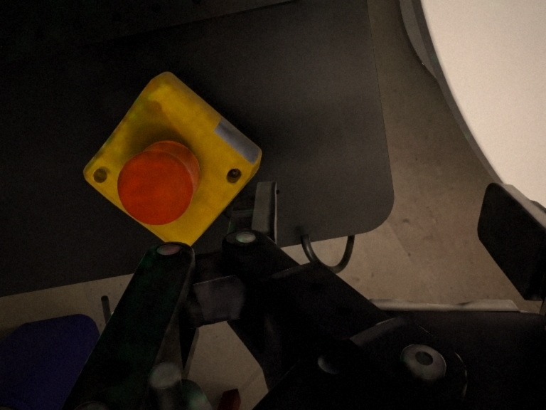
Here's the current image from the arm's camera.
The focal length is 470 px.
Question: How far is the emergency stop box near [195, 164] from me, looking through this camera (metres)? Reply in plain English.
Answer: About 0.254 m from the camera.

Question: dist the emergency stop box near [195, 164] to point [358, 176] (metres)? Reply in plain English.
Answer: 0.123 m or so.

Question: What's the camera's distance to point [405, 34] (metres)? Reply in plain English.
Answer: Roughly 1.030 m.

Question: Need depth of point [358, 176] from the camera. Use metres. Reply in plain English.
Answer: 0.325 m from the camera.

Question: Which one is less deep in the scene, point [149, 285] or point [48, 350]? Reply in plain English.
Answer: It looks like point [149, 285] is nearer.

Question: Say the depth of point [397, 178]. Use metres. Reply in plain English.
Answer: Its depth is about 1.119 m.

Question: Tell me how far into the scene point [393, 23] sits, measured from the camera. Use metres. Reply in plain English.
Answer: That's 1.025 m.

